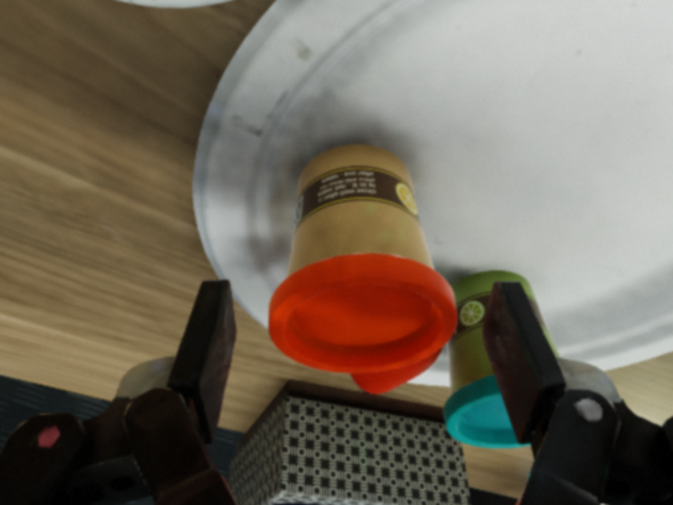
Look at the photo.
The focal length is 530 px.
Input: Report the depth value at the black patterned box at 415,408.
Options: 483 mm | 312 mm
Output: 312 mm
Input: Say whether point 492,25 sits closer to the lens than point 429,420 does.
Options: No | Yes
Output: Yes
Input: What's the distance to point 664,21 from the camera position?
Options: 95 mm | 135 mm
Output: 135 mm
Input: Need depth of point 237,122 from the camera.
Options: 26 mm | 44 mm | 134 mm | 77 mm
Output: 134 mm
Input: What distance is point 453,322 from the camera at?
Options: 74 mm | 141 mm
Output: 141 mm
